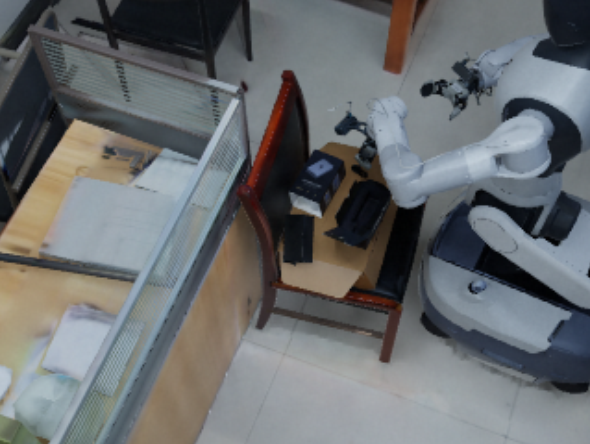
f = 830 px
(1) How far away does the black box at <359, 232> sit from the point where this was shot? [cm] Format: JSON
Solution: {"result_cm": 246}
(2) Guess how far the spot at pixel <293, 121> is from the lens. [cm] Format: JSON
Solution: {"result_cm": 244}
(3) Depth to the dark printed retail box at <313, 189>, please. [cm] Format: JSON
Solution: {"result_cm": 250}
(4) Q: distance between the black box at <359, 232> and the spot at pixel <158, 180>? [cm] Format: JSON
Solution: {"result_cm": 60}
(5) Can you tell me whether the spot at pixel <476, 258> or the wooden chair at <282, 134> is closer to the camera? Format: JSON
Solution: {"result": "wooden chair at <282, 134>"}
